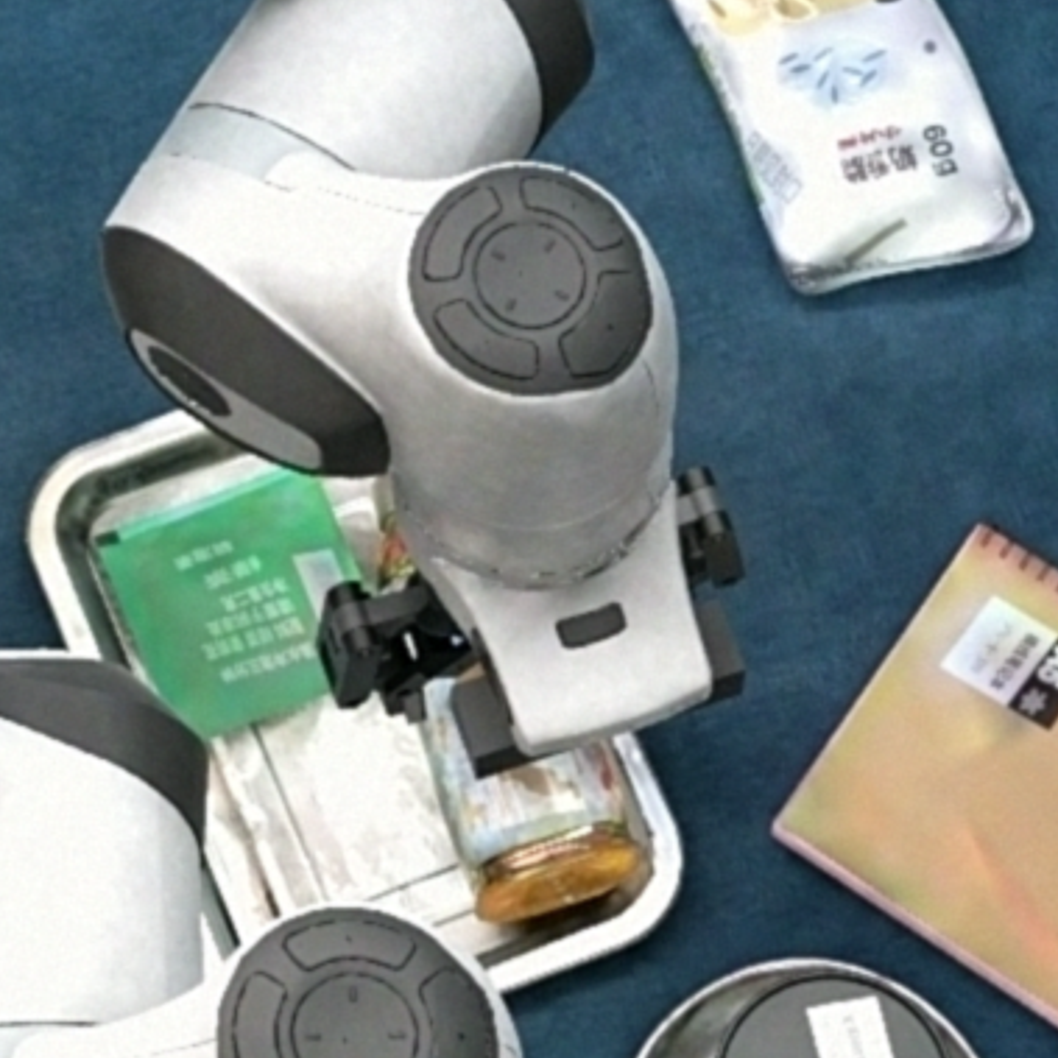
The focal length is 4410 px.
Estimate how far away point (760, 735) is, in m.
1.638
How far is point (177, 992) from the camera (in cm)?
115.7
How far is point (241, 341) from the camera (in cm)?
129.5
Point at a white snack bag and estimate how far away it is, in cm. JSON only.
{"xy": [780, 43], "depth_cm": 171.0}
